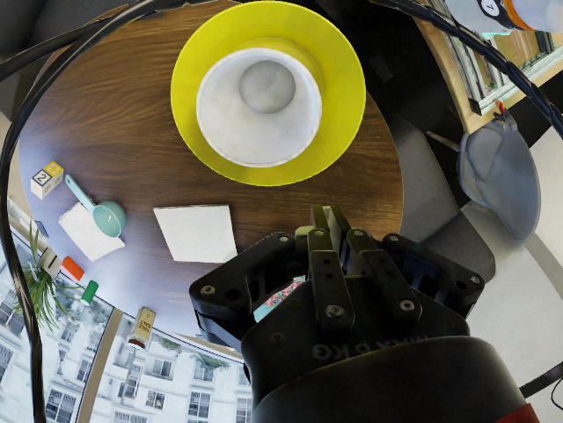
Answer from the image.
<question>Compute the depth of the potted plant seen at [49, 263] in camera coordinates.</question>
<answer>63 cm, roughly.</answer>
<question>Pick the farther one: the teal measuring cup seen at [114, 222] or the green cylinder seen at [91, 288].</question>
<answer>The green cylinder, it's more distant.</answer>
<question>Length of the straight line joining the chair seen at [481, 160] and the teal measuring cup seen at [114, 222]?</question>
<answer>Roughly 137 cm.</answer>
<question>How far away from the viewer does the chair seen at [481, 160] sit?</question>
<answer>Approximately 90 cm.</answer>
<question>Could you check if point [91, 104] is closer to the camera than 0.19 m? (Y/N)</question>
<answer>N</answer>
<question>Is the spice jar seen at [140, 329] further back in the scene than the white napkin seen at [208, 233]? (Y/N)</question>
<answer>Y</answer>
